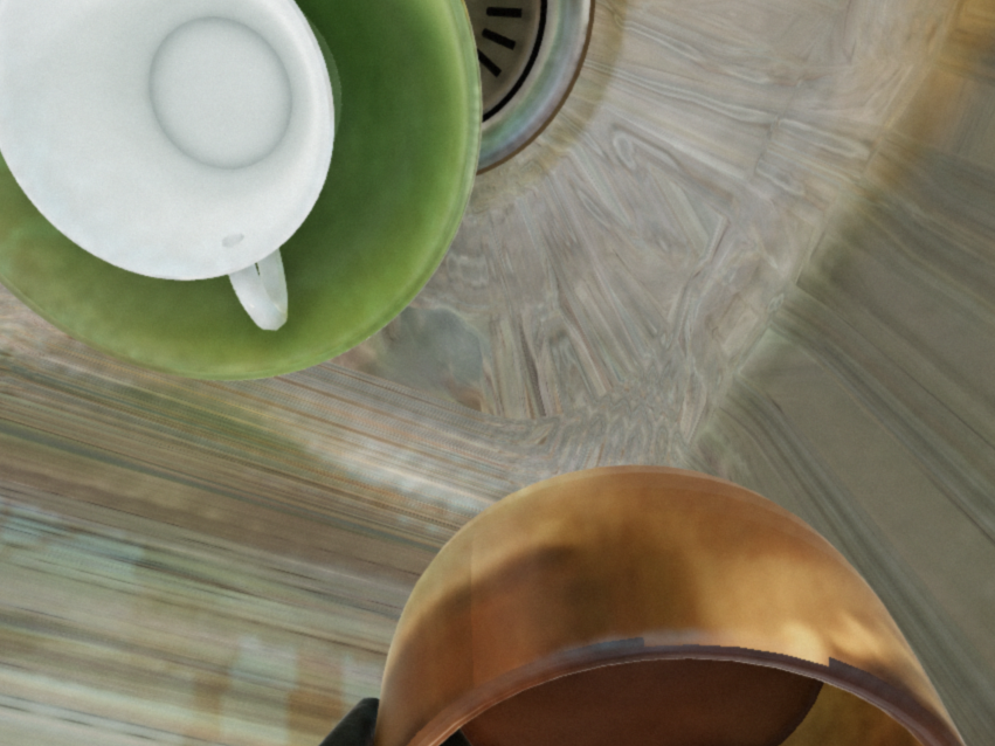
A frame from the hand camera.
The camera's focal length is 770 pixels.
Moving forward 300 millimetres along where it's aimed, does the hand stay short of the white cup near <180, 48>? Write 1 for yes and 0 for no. 0
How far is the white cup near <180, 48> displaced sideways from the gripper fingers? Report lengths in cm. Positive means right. -7.7
